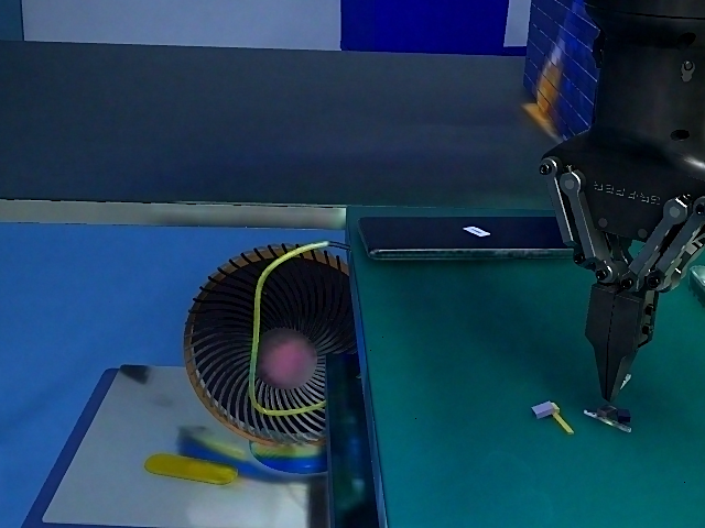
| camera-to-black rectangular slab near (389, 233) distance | 30.4 inches |
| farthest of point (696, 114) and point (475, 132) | Point (475, 132) |
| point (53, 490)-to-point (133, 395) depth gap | 7.7 inches |
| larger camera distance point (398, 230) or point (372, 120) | Point (372, 120) |
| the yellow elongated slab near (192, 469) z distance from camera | 44.9 inches |
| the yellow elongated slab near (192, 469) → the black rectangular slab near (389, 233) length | 19.0 inches |
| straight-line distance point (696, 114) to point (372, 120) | 28.7 inches |
